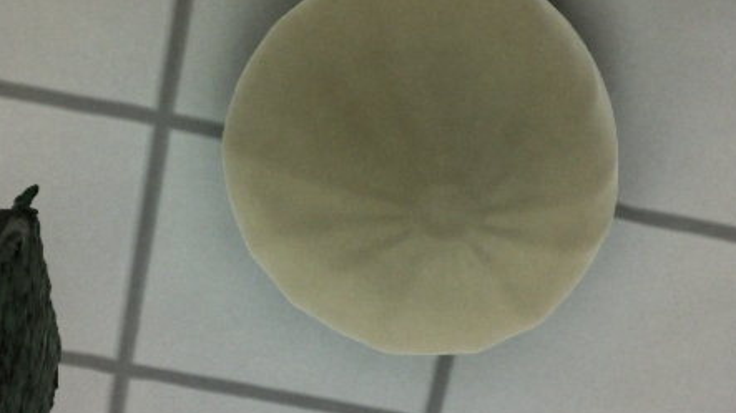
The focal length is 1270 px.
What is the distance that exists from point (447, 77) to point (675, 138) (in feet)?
0.172

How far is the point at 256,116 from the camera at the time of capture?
0.153 m

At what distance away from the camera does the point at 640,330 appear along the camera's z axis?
191 mm

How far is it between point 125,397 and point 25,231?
7.7cm

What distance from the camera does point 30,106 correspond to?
0.179 metres

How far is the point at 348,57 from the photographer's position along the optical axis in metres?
0.146

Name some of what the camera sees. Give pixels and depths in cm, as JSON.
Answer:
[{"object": "bun", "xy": [412, 130], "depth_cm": 14.1}]

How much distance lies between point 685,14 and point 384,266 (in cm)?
6.0

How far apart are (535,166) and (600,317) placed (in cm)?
5.4

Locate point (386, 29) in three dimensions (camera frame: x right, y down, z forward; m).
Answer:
(0.002, -0.020, 0.145)

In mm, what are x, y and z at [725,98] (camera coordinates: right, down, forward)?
(50, -15, 178)

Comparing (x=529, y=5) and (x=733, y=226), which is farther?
(x=733, y=226)

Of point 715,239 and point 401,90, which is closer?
point 401,90

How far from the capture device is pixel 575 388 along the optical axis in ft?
0.637

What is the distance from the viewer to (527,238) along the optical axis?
14.6 centimetres

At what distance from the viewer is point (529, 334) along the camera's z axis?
19.1cm

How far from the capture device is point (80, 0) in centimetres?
17.5

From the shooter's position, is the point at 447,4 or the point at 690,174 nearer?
the point at 447,4
